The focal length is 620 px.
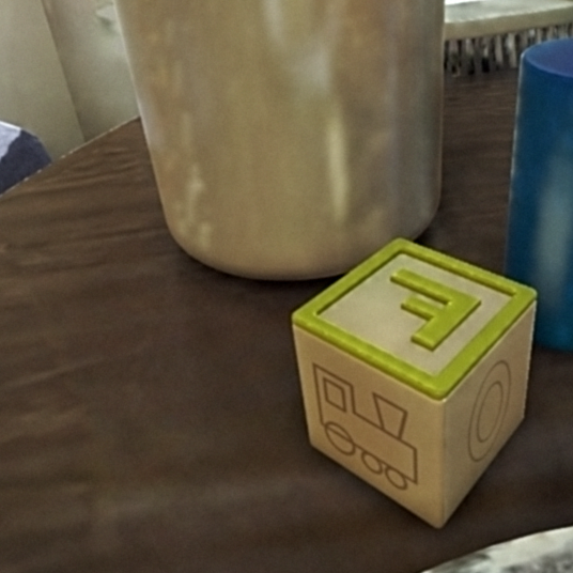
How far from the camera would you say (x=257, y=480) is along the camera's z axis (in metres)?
0.116

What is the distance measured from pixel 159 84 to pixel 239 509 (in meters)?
0.087

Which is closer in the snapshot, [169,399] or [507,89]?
[169,399]

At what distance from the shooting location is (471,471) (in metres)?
0.103

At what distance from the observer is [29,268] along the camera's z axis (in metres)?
0.182

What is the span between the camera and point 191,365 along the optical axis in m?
0.142

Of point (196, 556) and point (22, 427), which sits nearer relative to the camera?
point (196, 556)

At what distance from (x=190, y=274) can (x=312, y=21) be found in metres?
0.077

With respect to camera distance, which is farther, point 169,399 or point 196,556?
point 169,399

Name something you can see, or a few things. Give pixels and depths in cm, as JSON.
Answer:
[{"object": "letter block", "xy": [454, 352], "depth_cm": 9.1}]

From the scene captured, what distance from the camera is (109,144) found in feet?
0.814

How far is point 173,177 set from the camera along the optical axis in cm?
15.2

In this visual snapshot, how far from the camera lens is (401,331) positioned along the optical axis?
0.314ft

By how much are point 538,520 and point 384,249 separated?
52mm

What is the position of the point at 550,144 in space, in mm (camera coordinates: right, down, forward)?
(48, -26, 104)

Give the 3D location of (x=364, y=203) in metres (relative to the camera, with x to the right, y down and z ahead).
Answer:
(0.018, -0.020, 0.143)

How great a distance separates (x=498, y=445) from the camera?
0.109m

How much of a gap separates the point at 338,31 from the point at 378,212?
0.146ft
